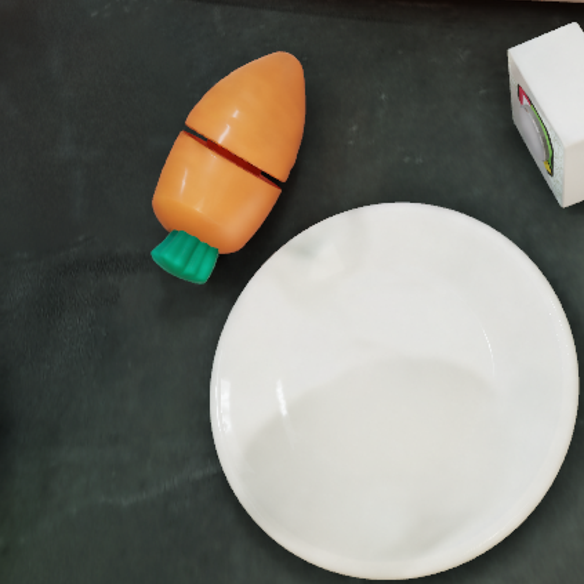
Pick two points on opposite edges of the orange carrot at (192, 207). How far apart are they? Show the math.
Physical size ≈ 3.2 cm
Opposite edges: (156, 187), (248, 240)
Size in pixels = sqrt((248 - 156)^2 + (240 - 187)^2) = 106 px
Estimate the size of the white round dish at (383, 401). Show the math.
Physical size ≈ 9.9 cm
Opposite edges: (394, 203), (394, 579)
Size in pixels = 579 - 203 = 376 px
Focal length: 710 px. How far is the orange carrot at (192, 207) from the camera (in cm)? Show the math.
Depth = focal length * physical size / size in pixels = 710 * 3.2 / 106 = 21.4 cm
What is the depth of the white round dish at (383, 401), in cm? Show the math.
Depth = focal length * physical size / size in pixels = 710 * 9.9 / 376 = 18.7 cm
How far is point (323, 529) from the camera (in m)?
0.17
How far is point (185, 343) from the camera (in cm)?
21.8
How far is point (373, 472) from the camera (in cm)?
18.4
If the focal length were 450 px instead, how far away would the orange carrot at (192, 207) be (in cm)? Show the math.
Depth = focal length * physical size / size in pixels = 450 * 3.2 / 106 = 13.6 cm
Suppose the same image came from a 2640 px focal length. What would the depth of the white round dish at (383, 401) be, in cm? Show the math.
Depth = focal length * physical size / size in pixels = 2640 * 9.9 / 376 = 69.5 cm
